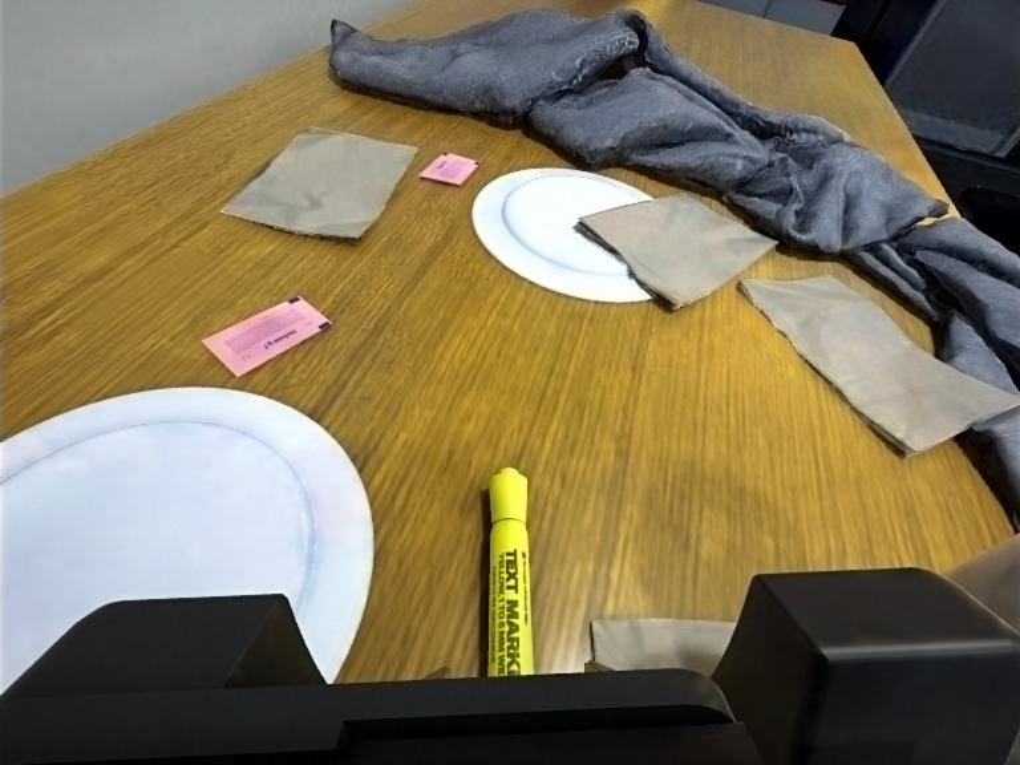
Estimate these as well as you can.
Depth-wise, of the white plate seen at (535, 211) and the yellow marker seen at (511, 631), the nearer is the yellow marker.
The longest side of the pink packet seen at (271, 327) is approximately six centimetres.
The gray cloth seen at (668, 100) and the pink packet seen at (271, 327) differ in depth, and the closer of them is the pink packet.
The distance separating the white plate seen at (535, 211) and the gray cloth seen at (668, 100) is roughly nineteen centimetres.
